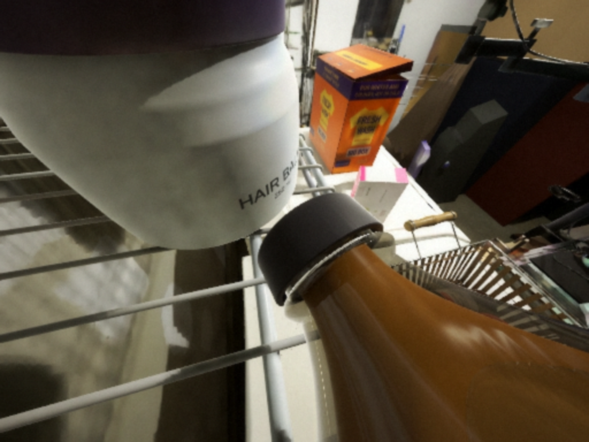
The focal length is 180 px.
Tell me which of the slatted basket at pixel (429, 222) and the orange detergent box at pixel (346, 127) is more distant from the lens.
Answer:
the orange detergent box
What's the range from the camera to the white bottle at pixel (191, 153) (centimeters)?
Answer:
about 4.8cm
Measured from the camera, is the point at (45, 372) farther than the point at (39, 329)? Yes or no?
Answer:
yes
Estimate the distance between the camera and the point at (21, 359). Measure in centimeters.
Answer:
about 19.1cm
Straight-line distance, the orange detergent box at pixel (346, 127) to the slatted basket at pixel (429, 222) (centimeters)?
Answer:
about 34.1cm
